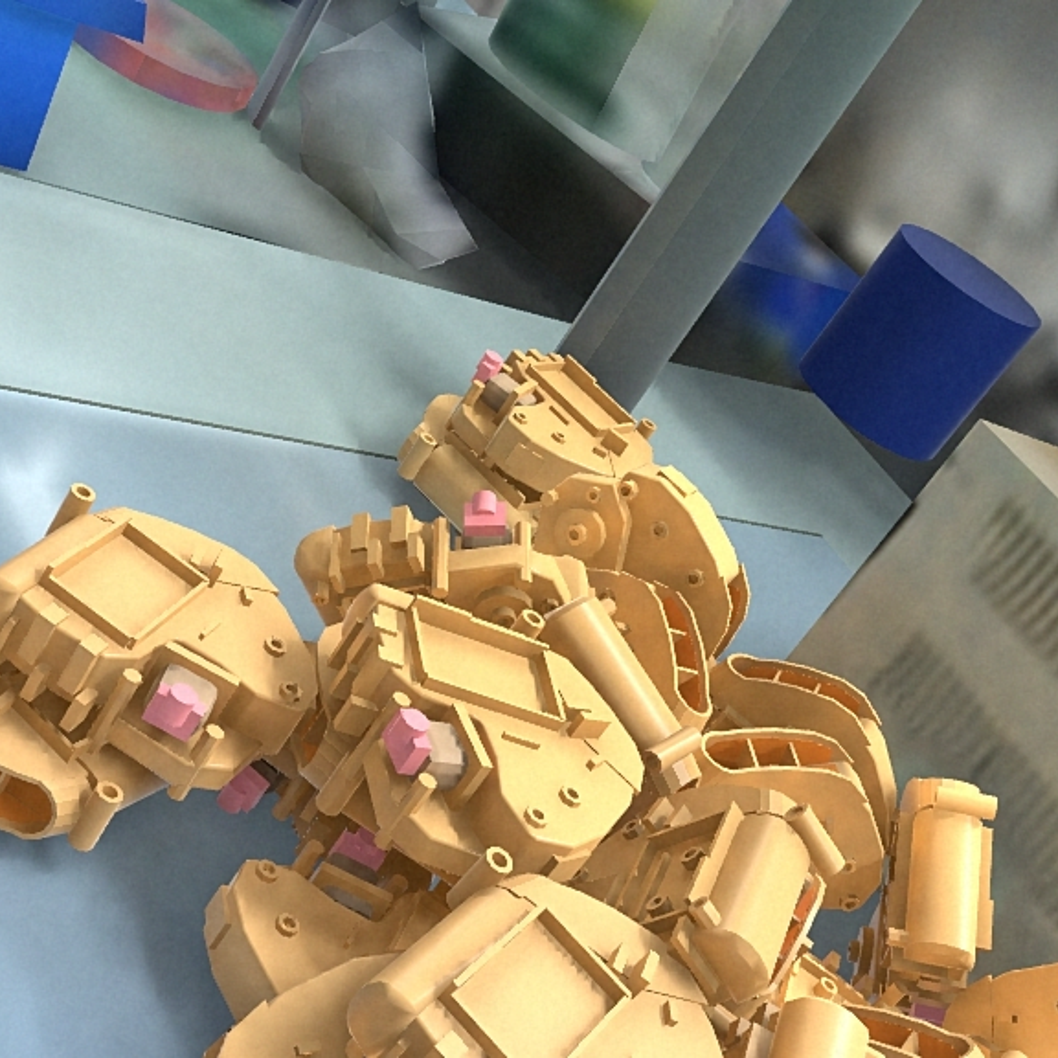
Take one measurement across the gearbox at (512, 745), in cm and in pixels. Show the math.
Real span ≈ 8.0 cm
Endpoints: (336, 715), (644, 768)
Span in pixels = √((644 - 336)² + (768 - 715)²) = 313 px
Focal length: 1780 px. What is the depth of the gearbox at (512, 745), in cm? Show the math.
Depth = focal length · real span / span in pixels = 1780 · 8.0 / 313 = 45.5 cm
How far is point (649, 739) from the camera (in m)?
0.481
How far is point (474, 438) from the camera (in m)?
0.657
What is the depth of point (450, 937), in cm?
37.1
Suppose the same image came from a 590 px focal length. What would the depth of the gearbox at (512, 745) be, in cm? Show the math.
Depth = focal length · real span / span in pixels = 590 · 8.0 / 313 = 15.1 cm
